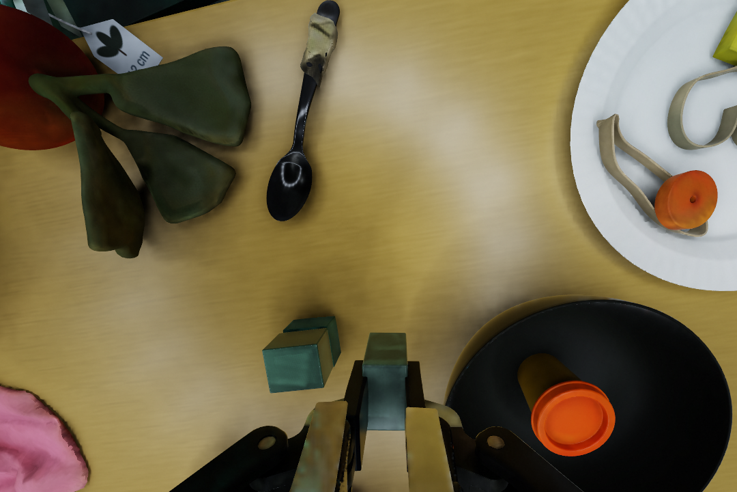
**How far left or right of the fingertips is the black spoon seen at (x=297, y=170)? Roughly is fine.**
Maybe 7 cm to the left.

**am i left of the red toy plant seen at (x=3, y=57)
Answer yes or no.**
no

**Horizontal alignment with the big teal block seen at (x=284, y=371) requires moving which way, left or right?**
left

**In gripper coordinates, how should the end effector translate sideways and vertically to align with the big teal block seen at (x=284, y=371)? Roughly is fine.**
Go 7 cm to the left and 3 cm down.

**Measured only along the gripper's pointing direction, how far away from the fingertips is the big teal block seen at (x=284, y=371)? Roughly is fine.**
Approximately 5 cm.

